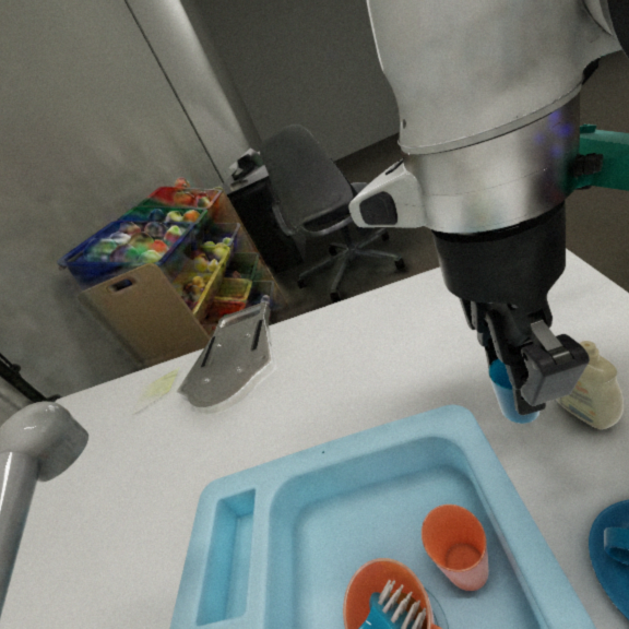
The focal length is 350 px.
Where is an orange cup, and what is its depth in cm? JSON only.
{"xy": [459, 533], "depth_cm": 26.4}
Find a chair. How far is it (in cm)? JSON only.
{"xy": [321, 185], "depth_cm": 177.0}
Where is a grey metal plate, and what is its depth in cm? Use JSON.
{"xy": [222, 380], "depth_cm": 60.7}
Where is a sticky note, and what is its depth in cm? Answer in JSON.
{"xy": [143, 400], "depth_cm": 69.5}
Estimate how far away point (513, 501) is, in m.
0.228
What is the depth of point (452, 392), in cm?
42.7
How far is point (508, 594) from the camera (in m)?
0.239
